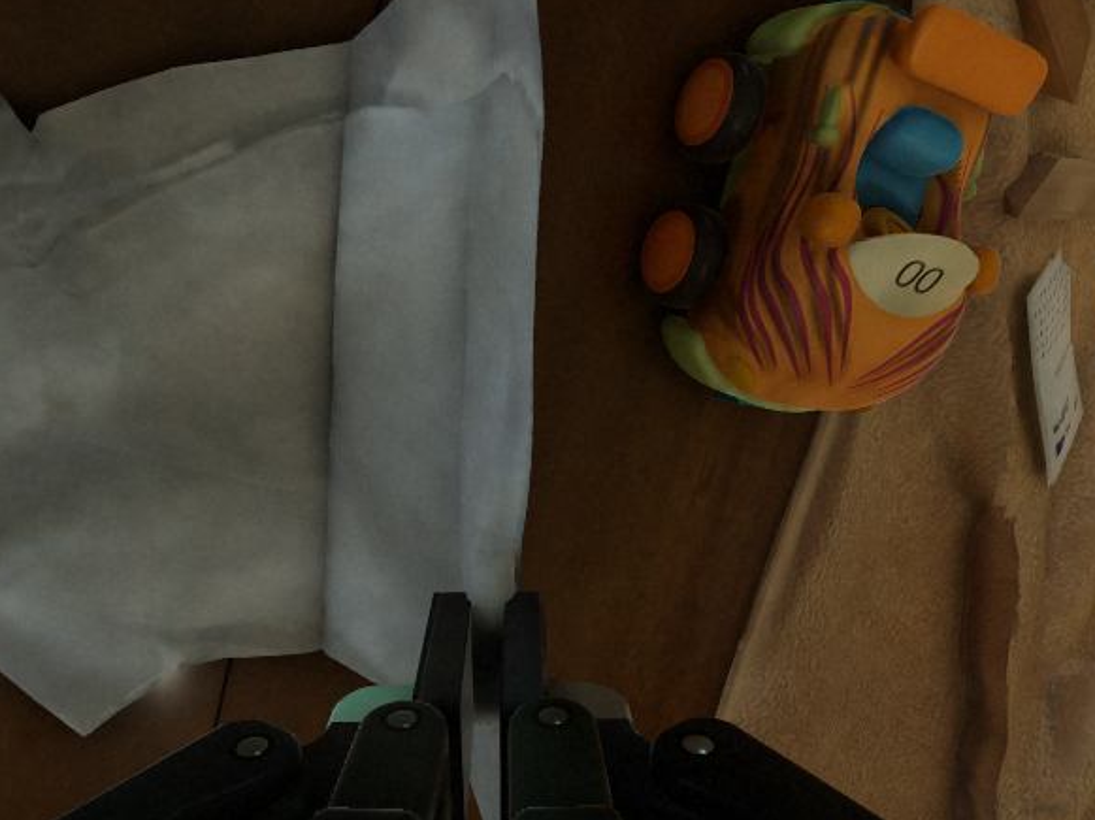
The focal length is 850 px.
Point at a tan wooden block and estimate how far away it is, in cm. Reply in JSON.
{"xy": [1026, 196], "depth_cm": 29.0}
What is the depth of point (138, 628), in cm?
21.4
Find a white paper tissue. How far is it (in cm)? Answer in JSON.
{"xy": [53, 459], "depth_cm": 19.8}
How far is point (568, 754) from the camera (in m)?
0.106
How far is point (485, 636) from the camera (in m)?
0.149
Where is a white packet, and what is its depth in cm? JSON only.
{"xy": [1050, 355], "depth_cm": 31.6}
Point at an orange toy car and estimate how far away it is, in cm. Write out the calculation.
Position in the image: (905, 123)
Edges: (784, 410), (882, 0)
Size in the image = √((882 − 784)² + (410 − 0)²) = 422 px
Physical size ≈ 11.5 cm
Depth = focal length × physical size ÷ size in the image = 850 × 11.5 ÷ 422 = 23.2 cm
